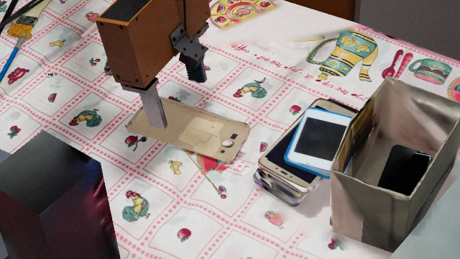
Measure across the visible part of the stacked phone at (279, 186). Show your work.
Actual span ≈ 6.9 cm
Edge pixels: (255, 174), (303, 199)
Span in pixels = √((303 - 255)² + (199 - 174)²) = 54 px
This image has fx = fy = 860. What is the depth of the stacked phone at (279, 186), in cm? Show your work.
Distance = focal length · actual span / span in pixels = 860 · 6.9 / 54 = 109.9 cm
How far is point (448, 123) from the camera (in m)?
1.045
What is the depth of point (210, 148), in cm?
111.3
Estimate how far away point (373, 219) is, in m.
0.957
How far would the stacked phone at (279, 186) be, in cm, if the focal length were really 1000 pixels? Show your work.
Distance = focal length · actual span / span in pixels = 1000 · 6.9 / 54 = 127.8 cm
